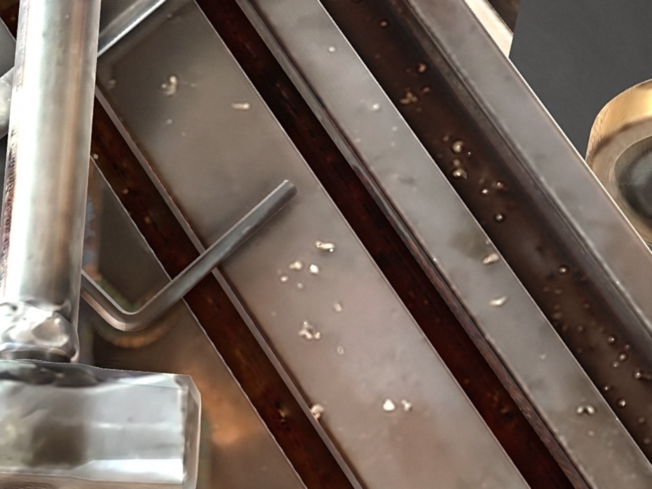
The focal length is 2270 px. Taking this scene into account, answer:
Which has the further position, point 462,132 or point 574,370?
point 462,132

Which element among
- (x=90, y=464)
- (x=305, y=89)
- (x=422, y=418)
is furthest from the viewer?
(x=305, y=89)

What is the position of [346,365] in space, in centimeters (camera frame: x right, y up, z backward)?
(0.6, -3.5, -65.8)

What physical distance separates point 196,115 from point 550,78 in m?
0.82

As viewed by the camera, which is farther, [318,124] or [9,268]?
[318,124]

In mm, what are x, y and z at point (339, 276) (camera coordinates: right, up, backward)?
(4, -9, -668)

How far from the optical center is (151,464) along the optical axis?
2.007ft

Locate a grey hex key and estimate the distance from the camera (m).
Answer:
(177,288), 0.659 m

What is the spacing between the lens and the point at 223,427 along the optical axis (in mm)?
650

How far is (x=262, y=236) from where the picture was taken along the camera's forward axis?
67.3 centimetres

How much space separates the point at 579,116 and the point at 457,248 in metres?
0.83

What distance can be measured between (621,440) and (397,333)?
71 mm

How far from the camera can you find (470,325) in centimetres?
66.9

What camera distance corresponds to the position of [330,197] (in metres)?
0.71

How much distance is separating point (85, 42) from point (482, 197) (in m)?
0.13

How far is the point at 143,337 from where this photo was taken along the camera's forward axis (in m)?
0.66

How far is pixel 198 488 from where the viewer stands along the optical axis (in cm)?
64.2

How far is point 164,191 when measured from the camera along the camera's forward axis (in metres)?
0.68
